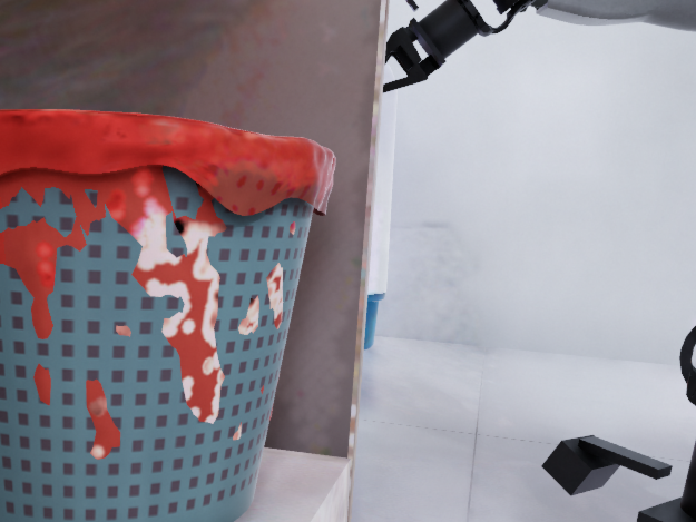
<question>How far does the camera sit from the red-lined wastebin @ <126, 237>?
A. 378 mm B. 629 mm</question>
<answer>A</answer>
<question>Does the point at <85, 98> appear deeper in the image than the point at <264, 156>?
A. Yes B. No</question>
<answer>A</answer>
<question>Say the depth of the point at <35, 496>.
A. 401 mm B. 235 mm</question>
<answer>A</answer>
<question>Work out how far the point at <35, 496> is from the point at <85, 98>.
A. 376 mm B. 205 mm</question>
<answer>A</answer>
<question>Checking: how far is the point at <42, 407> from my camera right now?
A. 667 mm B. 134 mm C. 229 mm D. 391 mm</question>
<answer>D</answer>
